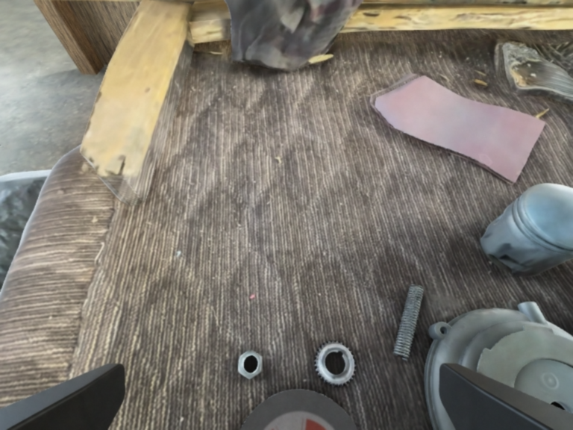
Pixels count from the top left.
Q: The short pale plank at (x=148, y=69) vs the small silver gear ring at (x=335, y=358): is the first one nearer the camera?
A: no
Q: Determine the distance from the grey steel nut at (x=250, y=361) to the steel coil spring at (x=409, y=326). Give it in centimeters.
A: 13.9 cm
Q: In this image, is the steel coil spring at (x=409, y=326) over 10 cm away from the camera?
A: yes
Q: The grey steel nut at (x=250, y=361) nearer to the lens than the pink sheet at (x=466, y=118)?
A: yes
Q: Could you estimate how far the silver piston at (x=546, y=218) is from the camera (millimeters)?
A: 216 mm
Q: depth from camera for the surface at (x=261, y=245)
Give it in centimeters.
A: 28.4 cm
